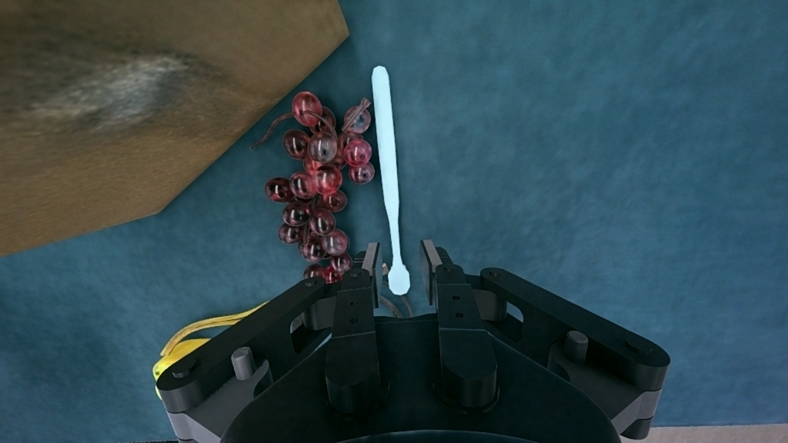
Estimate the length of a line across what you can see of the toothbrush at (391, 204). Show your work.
Real size ≈ 18.9 cm
Endpoints: (379, 66), (400, 295)
Size in pixels = √((400 − 379)² + (295 − 66)²) = 230 px
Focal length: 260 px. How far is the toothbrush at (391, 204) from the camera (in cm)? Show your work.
Distance from the camera = focal length × real size ÷ size in pixels = 260 × 18.9 ÷ 230 = 21.4 cm
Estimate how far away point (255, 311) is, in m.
0.092
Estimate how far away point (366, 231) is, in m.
0.237
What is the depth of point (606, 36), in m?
0.194
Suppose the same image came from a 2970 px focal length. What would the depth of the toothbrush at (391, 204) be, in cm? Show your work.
Distance from the camera = focal length × real size ÷ size in pixels = 2970 × 18.9 ÷ 230 = 244.1 cm
